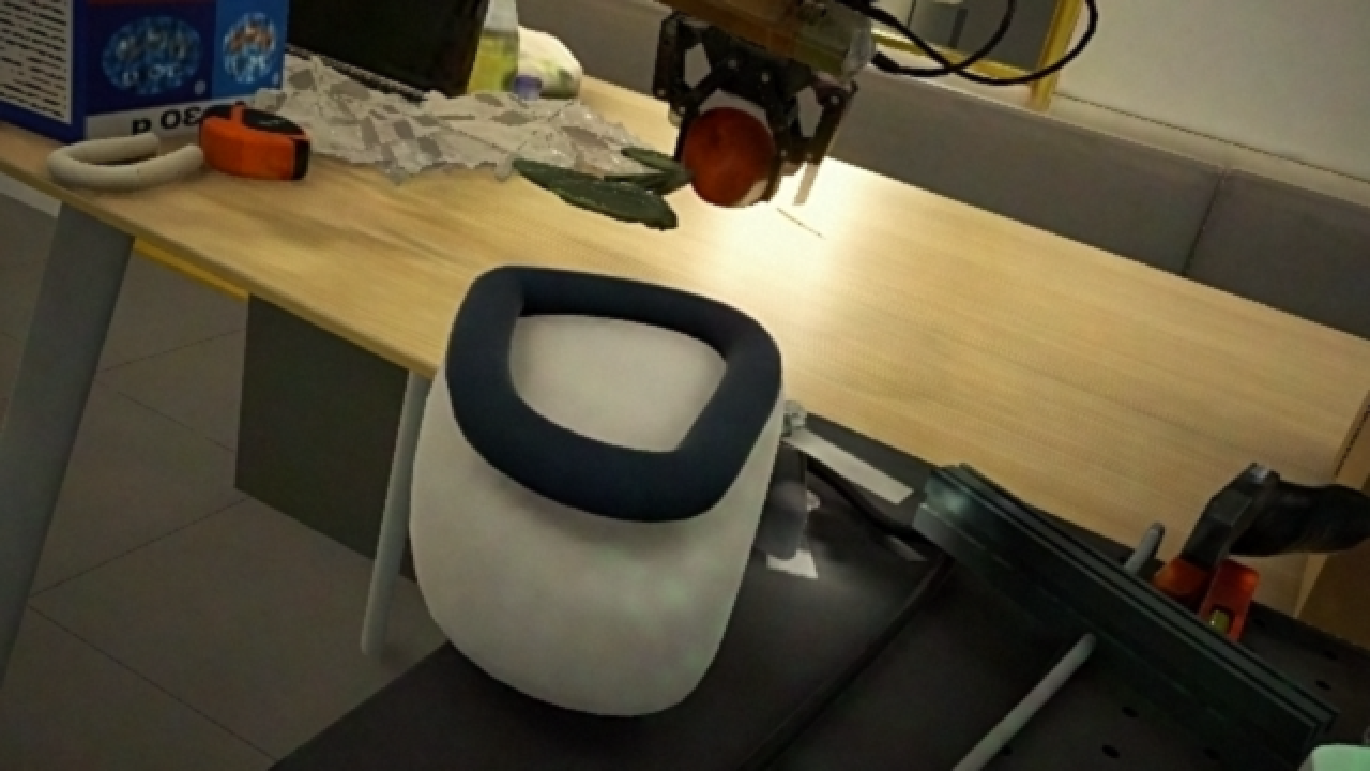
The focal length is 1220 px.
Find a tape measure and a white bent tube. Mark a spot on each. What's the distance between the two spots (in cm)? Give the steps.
Tape measure: at (238, 129), depth ~ 95.0 cm
White bent tube: at (110, 178), depth ~ 85.9 cm
Gap across the image ~ 7.8 cm
Depth gap = 95.0 - 85.9 = 9.1 cm
Distance = sqrt(gap across the image**2 + depth gap**2) = sqrt(7.8**2 + 9.1**2) = 12.0 cm
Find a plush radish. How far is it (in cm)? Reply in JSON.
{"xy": [718, 142], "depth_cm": 85.2}
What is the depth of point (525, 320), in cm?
39.0
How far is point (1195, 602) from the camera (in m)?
0.454
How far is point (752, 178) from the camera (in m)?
0.858
